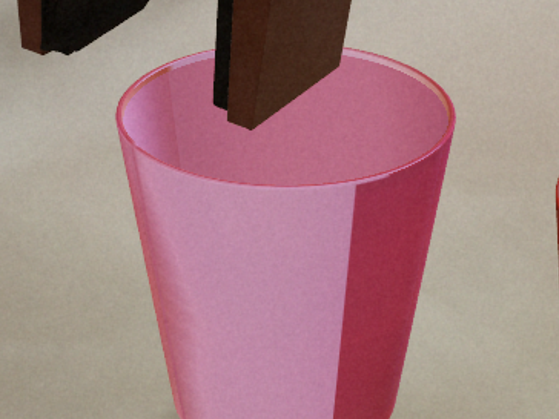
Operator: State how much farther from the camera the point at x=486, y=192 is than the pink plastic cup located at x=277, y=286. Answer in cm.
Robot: About 16.0 cm.
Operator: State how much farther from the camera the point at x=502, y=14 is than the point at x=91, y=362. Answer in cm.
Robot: About 21.7 cm.
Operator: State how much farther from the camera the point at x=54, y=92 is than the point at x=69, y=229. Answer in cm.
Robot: About 8.7 cm.
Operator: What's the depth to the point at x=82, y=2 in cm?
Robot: About 22.8 cm.
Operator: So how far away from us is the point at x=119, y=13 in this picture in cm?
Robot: About 23.6 cm.
